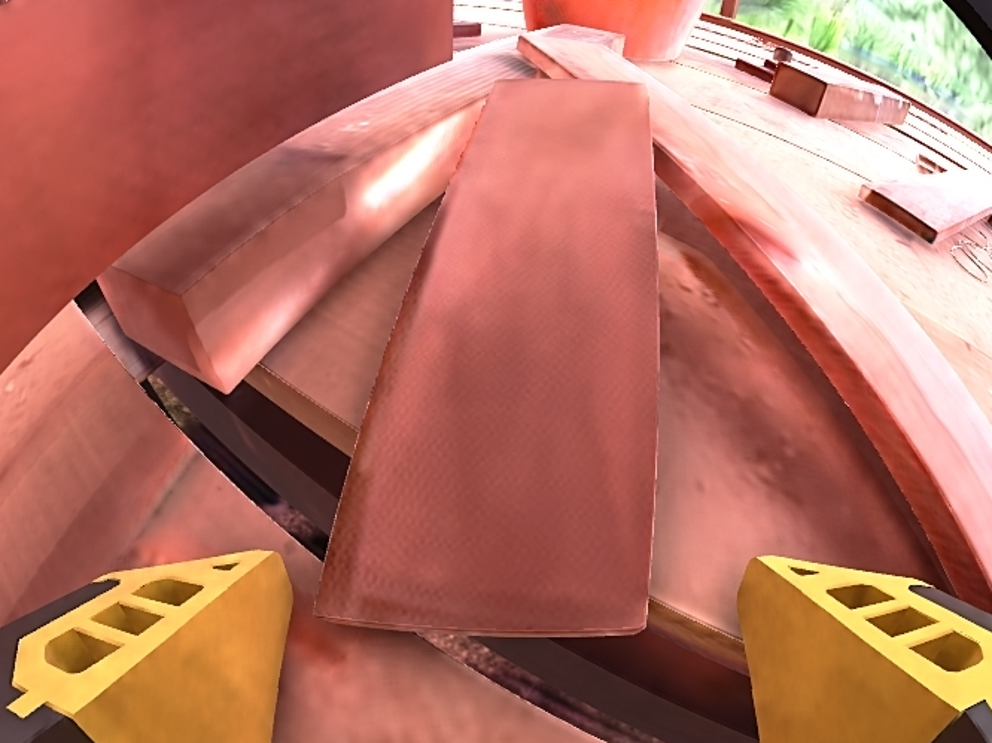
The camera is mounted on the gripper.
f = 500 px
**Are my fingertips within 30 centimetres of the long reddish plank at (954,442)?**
yes

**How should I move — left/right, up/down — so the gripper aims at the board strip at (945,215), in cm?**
right by 31.4 centimetres and up by 8.3 centimetres

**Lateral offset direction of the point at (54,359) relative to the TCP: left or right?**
left

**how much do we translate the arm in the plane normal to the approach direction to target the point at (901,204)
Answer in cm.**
right by 26.1 centimetres and up by 8.3 centimetres

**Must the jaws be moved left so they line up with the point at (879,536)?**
no

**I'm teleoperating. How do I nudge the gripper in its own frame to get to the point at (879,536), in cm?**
right by 10.2 centimetres, down by 1.3 centimetres and forward by 1.5 centimetres

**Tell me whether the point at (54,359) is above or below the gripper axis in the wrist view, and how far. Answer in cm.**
up by 3.2 centimetres

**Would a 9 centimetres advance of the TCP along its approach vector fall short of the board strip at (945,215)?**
yes

